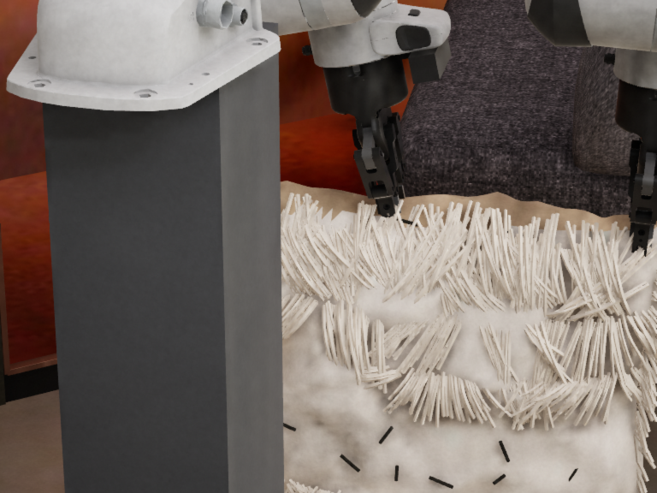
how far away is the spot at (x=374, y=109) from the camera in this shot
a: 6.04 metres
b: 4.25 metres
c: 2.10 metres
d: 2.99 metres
c

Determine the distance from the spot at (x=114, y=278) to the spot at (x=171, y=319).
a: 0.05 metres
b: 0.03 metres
a

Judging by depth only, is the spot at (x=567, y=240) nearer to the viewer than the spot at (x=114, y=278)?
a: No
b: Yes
a

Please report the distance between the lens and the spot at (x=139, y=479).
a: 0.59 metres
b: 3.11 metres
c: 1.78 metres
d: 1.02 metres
c

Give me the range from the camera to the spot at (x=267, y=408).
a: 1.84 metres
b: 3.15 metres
a

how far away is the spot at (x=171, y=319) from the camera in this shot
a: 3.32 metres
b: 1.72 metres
b

